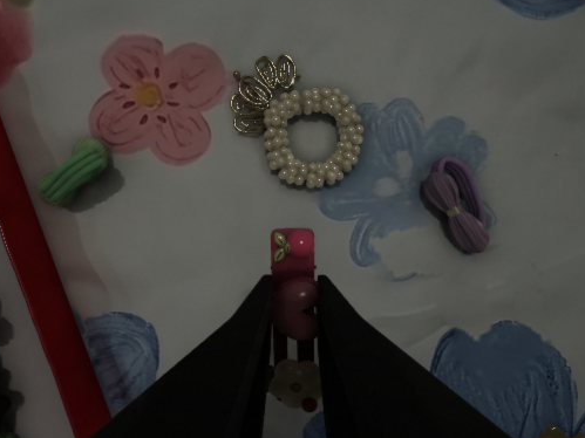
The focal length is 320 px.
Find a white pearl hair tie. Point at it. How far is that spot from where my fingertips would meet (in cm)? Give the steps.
Where the fingertips would meet: pixel (294, 288), depth ≈ 11.7 cm
White pearl hair tie: pixel (341, 162), depth ≈ 19.0 cm
Forward = object depth - fingertip depth = 19.0 - 11.7 = 7.3 cm
Right of the fingertips ≈ 2.7 cm
Down from the fingertips ≈ -5.8 cm
Total distance = √(forward² + right² + down²) = √(7.3² + 2.7² + (-5.8)²) = 9.7 cm
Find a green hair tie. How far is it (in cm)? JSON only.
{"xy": [83, 159], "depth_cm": 16.6}
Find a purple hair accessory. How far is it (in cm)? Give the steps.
Position in the image: (469, 225)
Edges: (434, 162), (486, 245)
Size in the image = √((486 - 434)² + (245 - 162)²) = 98 px
Physical size ≈ 5.7 cm
Depth = focal length · physical size / size in the image = 320 · 5.7 / 98 = 18.6 cm
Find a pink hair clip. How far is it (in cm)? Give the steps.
Position in the image: (300, 313)
Edges: (294, 228), (294, 408)
Size in the image = 408 - 228 = 180 px
Physical size ≈ 6.0 cm
Depth = focal length · physical size / size in the image = 320 · 6.0 / 180 = 10.7 cm
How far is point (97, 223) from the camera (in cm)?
19.9
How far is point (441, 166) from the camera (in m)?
0.195
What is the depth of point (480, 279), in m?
0.203
